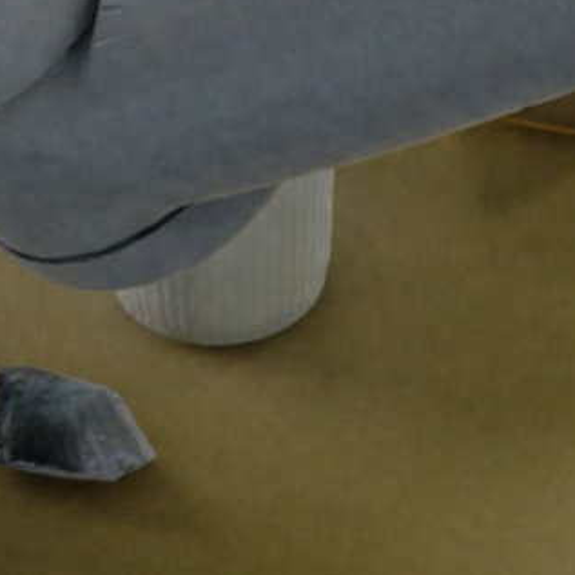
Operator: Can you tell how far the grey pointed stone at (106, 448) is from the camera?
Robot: 1.22 m
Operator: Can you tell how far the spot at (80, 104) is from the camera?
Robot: 0.81 m
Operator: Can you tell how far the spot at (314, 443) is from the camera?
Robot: 1.25 m
